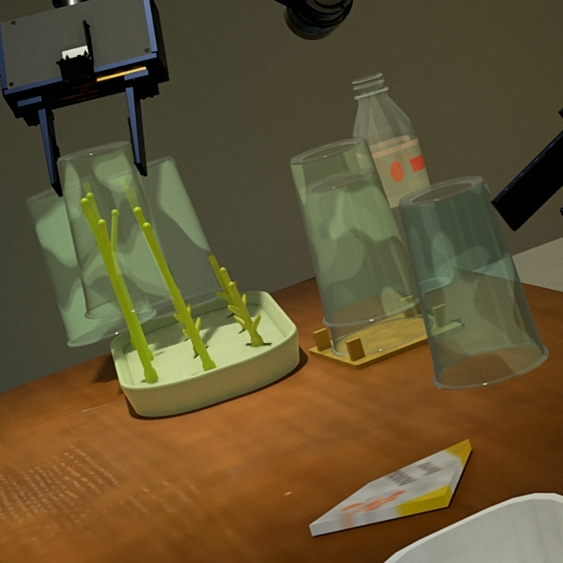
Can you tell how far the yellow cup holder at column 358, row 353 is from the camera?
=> 1.49 meters
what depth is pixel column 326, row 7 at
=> 1.76 meters
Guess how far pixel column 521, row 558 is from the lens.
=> 0.91 meters
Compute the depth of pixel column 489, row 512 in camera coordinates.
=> 0.91 meters
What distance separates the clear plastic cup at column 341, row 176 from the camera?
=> 1.47 meters
